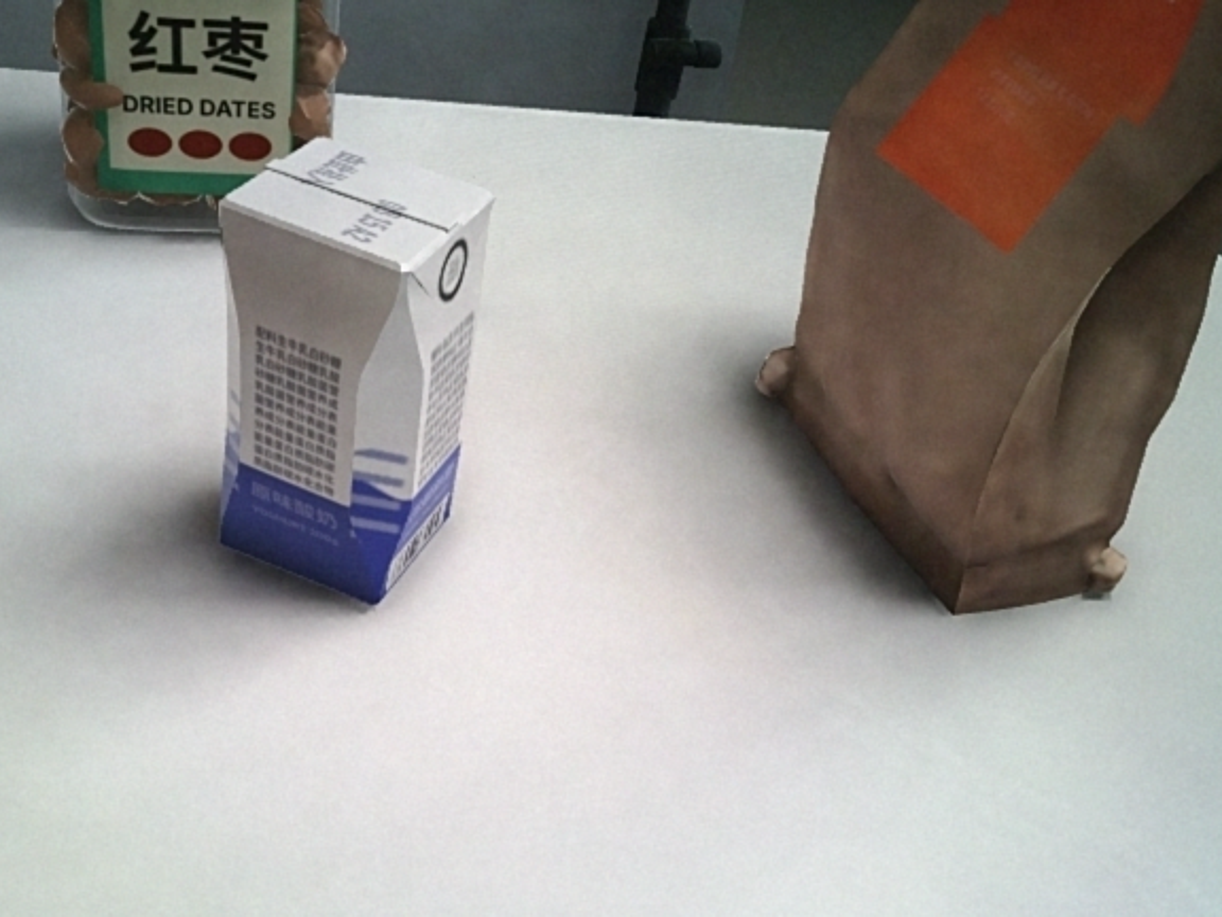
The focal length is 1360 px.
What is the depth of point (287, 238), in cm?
28.4
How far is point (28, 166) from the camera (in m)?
0.493
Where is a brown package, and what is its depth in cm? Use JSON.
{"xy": [966, 268], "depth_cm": 34.3}
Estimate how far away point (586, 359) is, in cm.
43.9
